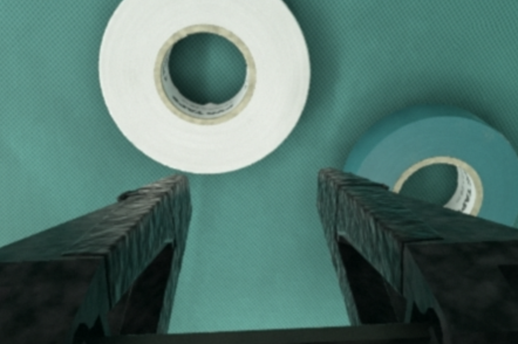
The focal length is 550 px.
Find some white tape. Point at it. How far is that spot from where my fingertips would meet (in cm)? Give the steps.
Where the fingertips would meet: at (253, 182), depth ~ 17.0 cm
White tape: at (128, 60), depth ~ 19.9 cm
Forward = object depth - fingertip depth = 19.9 - 17.0 = 2.9 cm
Right of the fingertips ~ -4.5 cm
Down from the fingertips ~ -4.3 cm
Distance = sqrt(forward**2 + right**2 + down**2) = sqrt(2.9**2 + (-4.5)**2 + (-4.3)**2) = 6.9 cm
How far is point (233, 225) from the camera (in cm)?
24.7
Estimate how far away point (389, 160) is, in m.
0.22
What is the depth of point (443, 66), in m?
0.22
